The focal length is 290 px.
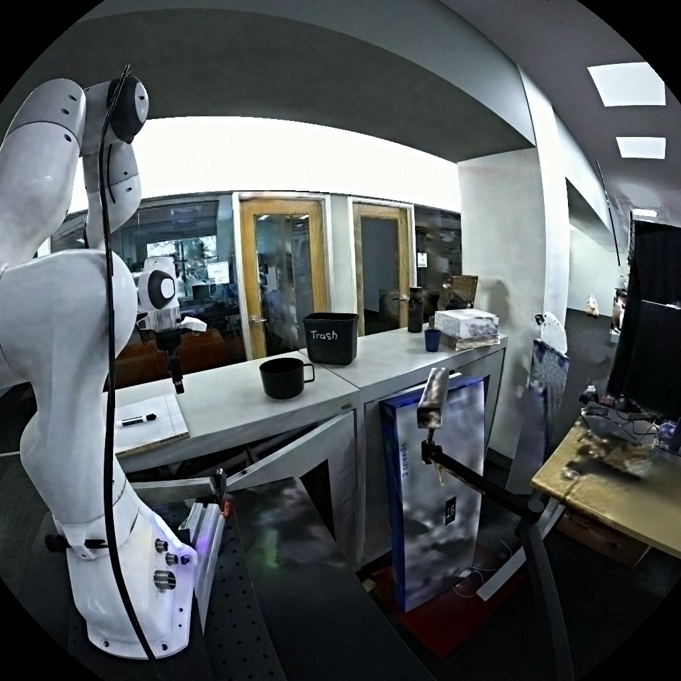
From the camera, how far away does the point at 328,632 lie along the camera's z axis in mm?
218

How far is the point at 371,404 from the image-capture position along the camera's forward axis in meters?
0.872

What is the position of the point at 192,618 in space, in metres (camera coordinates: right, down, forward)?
(-0.167, 0.313, 0.179)

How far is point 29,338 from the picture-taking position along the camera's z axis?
0.123m

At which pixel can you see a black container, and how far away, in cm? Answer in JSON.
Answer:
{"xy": [281, 386], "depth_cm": 74.2}

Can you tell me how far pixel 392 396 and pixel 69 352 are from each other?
86.0cm

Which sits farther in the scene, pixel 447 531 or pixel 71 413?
pixel 447 531

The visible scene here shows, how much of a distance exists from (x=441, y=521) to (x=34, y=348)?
3.886 feet

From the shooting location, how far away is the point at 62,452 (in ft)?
0.487

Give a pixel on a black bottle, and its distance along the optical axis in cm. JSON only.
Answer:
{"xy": [414, 312], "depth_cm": 135.4}

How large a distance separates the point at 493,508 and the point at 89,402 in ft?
6.352

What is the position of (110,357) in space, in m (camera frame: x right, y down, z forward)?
(-0.173, 0.013, 0.166)

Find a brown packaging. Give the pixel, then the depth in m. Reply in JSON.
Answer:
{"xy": [481, 343], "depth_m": 1.059}

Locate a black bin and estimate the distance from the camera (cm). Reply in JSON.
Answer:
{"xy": [336, 349], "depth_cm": 97.9}

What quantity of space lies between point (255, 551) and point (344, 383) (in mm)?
573

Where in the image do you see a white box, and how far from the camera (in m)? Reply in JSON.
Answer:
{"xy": [470, 324], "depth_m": 1.085}

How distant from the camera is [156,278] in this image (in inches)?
20.04

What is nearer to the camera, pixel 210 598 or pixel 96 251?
pixel 96 251

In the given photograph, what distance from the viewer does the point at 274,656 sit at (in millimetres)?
173

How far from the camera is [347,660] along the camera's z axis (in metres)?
0.179

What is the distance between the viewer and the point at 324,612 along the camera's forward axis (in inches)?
9.77

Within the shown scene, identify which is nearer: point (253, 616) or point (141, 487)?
point (253, 616)
